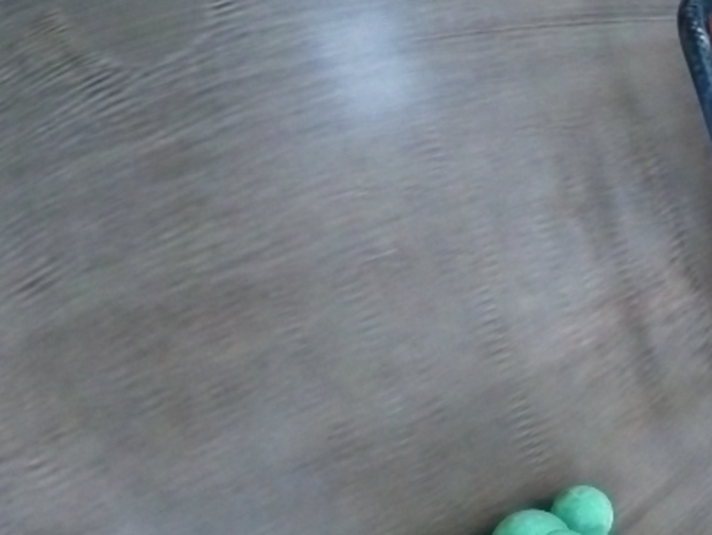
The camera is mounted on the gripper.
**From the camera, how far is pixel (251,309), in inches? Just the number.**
4.4

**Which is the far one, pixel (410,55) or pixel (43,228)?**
pixel (410,55)

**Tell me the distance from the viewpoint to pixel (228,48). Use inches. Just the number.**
4.4

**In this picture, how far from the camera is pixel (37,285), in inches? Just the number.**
3.9

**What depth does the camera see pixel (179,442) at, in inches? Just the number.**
4.2

